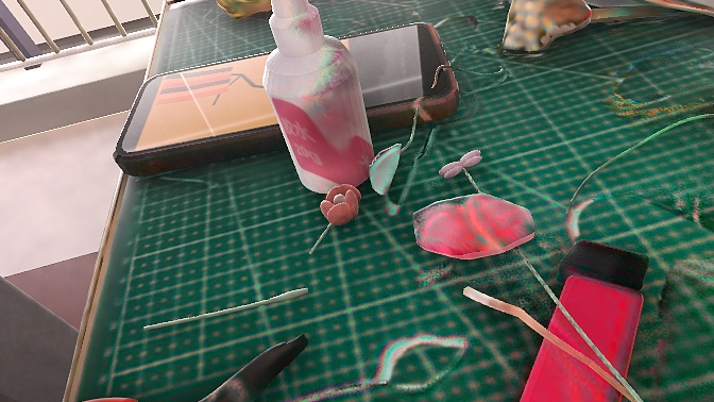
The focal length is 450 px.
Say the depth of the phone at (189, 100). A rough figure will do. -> 24 cm
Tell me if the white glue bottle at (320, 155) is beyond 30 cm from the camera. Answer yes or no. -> No
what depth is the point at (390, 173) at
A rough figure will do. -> 18 cm
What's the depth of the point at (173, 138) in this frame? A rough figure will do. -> 21 cm
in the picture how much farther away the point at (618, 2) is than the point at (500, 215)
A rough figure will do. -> 9 cm
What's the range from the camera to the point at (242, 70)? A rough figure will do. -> 25 cm
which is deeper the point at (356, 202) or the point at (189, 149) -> The point at (189, 149)
